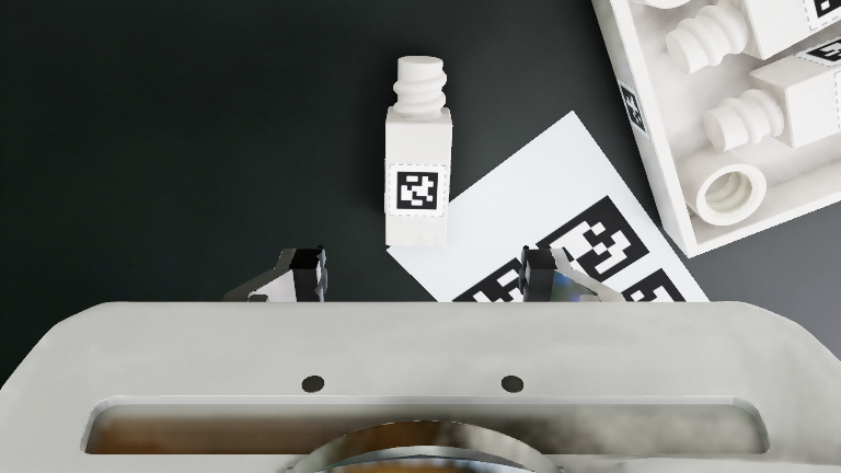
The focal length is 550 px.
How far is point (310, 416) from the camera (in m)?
0.119
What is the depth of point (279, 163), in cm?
28.4
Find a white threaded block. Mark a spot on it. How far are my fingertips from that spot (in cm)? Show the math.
Where the fingertips would meet: pixel (423, 264), depth ≈ 20.6 cm
White threaded block: pixel (410, 120), depth ≈ 24.6 cm
Forward = object depth - fingertip depth = 24.6 - 20.6 = 4.0 cm
Right of the fingertips ≈ -0.6 cm
Down from the fingertips ≈ -6.3 cm
Distance = √(forward² + right² + down²) = √(4.0² + (-0.6)² + (-6.3)²) = 7.5 cm
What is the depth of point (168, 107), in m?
0.270
